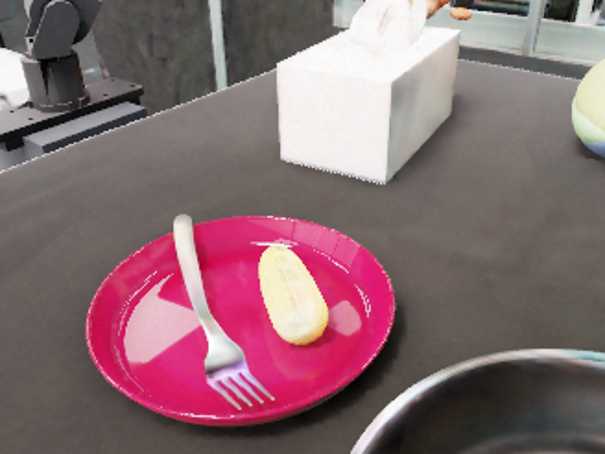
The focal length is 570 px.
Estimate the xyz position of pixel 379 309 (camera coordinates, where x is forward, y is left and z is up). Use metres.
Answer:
(0.360, -0.049, -0.052)

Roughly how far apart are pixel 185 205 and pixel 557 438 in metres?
0.337

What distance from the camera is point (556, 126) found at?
630mm

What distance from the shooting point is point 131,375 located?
1.075 feet

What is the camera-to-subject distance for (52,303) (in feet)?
1.277

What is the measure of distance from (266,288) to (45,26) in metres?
0.437

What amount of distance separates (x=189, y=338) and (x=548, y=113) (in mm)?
520

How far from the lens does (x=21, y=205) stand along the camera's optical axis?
0.502 m

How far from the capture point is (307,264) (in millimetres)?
414

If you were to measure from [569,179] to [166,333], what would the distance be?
15.31 inches

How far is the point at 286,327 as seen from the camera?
1.075 feet

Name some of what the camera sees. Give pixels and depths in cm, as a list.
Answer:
- yellow toy corn cob (299, 290): 33.5 cm
- white tissue box (364, 124): 50.1 cm

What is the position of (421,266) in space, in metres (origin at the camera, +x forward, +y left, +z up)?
(0.415, -0.088, -0.029)

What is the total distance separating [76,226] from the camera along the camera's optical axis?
1.548ft

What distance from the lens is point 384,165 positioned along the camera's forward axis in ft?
1.674
